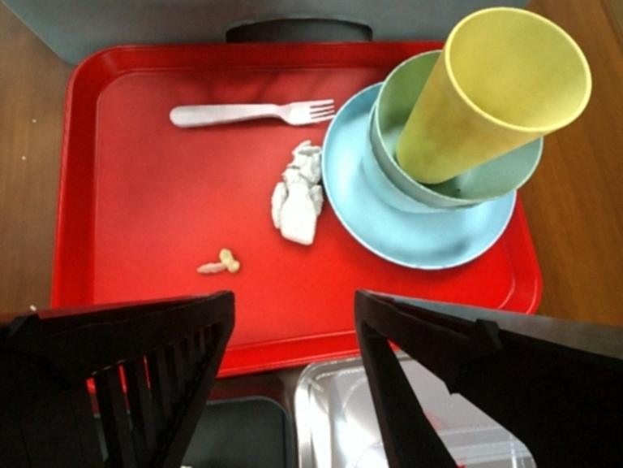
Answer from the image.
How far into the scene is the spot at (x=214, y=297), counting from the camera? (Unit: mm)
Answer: 64 millimetres
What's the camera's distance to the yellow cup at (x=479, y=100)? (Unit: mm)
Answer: 156 millimetres
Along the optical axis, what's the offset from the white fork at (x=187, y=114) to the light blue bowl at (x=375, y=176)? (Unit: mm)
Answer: -31 millimetres
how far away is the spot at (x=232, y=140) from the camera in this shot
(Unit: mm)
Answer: 206 millimetres
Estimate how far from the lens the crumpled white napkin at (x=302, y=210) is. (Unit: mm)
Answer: 173 millimetres
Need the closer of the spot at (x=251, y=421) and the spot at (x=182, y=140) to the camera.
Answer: the spot at (x=251, y=421)
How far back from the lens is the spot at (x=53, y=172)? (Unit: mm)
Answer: 191 millimetres
